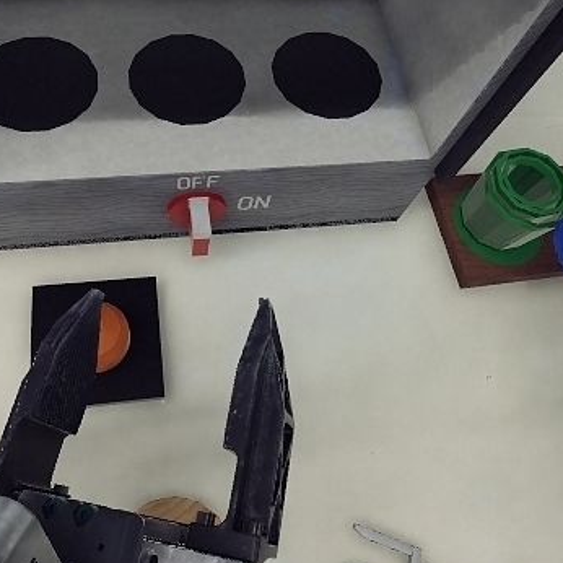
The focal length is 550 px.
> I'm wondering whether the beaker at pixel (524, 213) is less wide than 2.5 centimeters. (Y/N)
N.
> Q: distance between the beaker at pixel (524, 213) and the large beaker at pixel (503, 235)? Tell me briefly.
Best guess: 2.3 centimeters.
